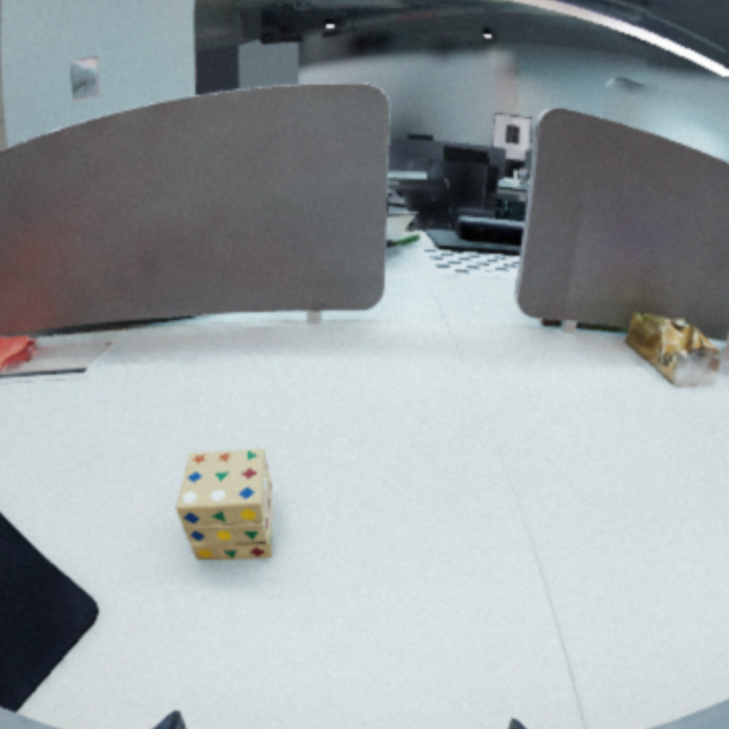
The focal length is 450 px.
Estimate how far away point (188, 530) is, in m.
0.282
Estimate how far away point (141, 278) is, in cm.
58.6
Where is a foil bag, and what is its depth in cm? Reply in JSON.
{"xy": [677, 357], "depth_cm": 52.2}
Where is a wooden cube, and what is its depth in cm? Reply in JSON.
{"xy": [222, 482], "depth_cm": 28.7}
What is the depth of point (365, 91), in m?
0.439
